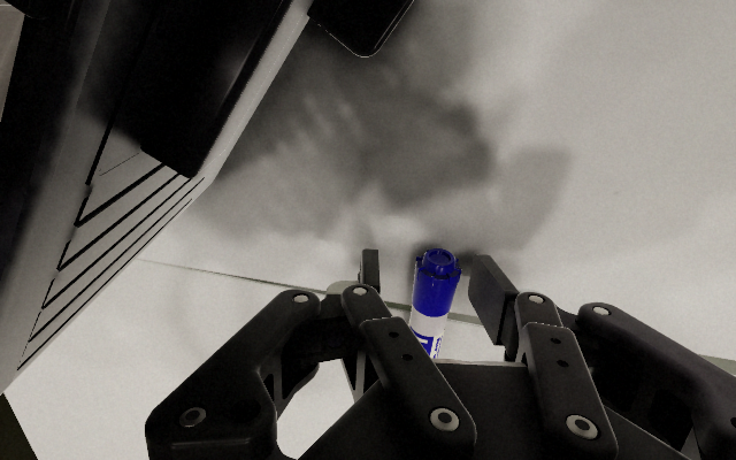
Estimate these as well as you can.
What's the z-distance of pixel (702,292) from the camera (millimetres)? The camera is 180 mm from pixel (702,292).
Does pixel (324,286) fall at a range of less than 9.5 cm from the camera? No
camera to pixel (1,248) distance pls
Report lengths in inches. That's 1.5 in.
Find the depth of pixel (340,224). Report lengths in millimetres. 168 mm, roughly.
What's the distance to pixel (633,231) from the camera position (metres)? Roughly 0.164 m.
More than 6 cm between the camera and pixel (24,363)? Yes
